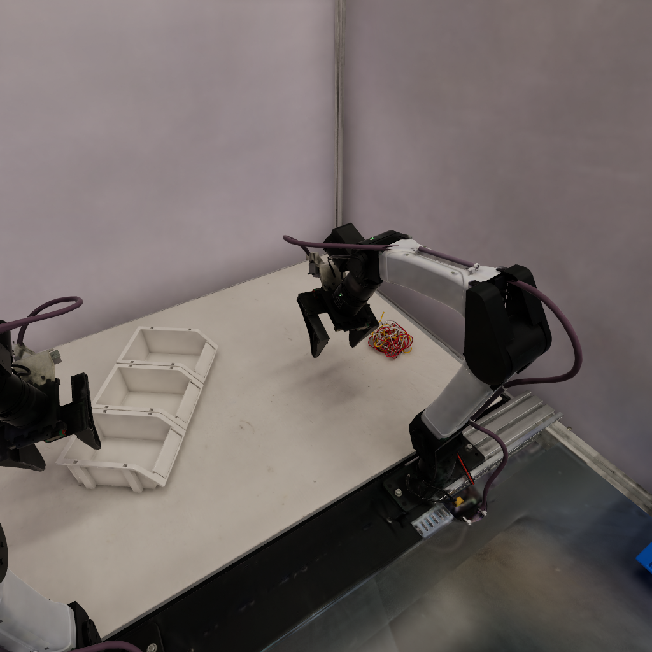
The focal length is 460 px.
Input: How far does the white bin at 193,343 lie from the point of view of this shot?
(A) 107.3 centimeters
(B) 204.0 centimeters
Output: A
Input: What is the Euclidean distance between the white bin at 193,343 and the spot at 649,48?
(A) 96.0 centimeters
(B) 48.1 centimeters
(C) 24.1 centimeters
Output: A
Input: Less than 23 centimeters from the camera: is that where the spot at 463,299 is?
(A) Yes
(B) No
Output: B
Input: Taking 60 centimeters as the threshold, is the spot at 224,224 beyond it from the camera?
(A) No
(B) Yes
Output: B
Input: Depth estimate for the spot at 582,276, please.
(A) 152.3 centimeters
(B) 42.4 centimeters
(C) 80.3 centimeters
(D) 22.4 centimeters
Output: C
